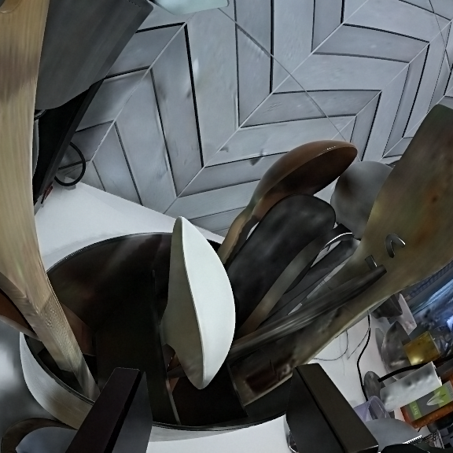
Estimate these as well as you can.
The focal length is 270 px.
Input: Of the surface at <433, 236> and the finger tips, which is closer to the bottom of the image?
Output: The finger tips
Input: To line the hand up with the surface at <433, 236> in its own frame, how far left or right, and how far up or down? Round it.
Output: Right by 10 centimeters, then up by 4 centimeters
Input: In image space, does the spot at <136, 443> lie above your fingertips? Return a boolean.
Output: False
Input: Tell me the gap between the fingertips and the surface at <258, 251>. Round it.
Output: About 11 centimeters
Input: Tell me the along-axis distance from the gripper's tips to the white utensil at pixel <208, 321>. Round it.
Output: About 2 centimeters
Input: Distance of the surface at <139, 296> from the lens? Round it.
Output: About 18 centimeters
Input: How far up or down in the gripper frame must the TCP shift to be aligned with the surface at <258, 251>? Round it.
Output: Up by 3 centimeters
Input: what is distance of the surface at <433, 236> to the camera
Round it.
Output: About 10 centimeters
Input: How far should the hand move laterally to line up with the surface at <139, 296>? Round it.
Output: Left by 5 centimeters
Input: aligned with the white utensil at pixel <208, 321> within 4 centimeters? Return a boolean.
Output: True
